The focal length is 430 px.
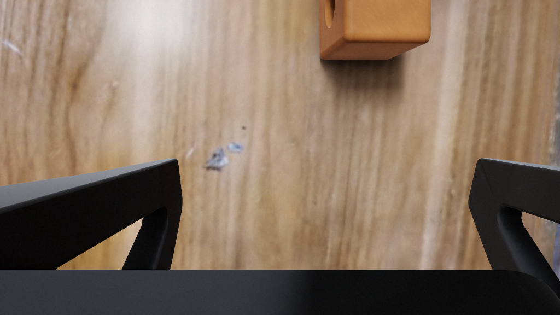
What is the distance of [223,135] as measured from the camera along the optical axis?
0.240m

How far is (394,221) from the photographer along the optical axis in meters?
0.257

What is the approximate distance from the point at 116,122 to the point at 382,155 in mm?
153

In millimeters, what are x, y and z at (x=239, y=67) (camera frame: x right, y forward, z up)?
(-23, 239, 50)

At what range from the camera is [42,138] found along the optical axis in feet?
0.749

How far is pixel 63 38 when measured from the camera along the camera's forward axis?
0.743 ft

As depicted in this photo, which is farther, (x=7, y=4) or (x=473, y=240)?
(x=473, y=240)

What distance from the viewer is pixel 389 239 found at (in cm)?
25.7

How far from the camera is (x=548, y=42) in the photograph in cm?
26.2

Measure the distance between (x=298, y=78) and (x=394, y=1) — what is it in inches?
2.78

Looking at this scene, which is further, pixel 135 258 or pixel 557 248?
pixel 557 248

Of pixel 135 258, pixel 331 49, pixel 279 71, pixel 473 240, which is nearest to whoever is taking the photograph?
pixel 135 258

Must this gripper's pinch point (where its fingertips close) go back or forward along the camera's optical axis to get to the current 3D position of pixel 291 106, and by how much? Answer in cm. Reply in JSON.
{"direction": "forward", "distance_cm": 13.2}

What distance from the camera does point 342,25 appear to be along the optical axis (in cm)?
19.4

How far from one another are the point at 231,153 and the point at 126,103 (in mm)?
63

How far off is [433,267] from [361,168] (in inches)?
3.04

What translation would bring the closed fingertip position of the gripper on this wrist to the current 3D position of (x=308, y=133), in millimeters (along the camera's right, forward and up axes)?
(4, 134, 20)

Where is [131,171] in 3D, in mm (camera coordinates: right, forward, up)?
(-27, 79, -3)

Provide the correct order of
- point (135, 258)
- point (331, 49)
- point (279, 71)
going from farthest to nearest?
point (279, 71), point (331, 49), point (135, 258)

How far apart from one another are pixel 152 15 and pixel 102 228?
0.627 feet

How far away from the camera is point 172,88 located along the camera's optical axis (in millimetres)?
235

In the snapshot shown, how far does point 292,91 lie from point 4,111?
0.154 meters

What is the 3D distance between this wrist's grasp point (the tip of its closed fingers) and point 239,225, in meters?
0.141

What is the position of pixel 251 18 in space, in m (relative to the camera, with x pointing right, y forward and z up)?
(-0.016, 0.238, 0.078)

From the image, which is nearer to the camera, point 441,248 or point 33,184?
point 33,184

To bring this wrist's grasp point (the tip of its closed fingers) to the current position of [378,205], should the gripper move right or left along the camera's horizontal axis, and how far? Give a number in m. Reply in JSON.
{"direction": "right", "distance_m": 0.047}

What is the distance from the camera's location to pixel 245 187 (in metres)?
0.244
